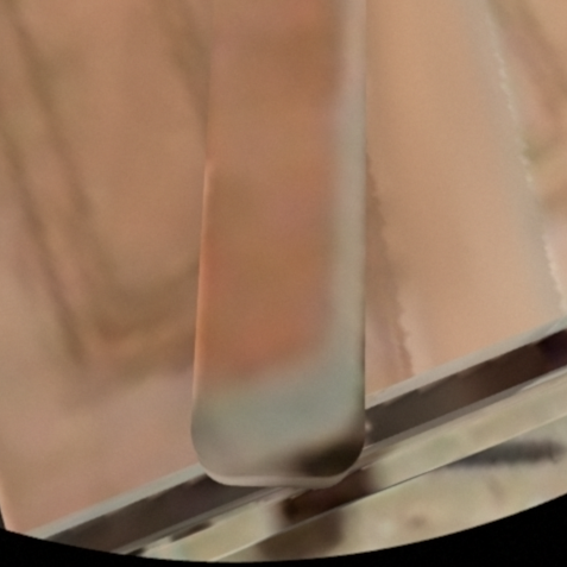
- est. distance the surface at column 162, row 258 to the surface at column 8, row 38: 4 centimetres
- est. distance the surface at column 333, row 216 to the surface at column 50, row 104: 5 centimetres
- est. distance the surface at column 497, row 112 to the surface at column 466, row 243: 2 centimetres
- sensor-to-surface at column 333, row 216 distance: 15 centimetres
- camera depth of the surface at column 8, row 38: 17 centimetres
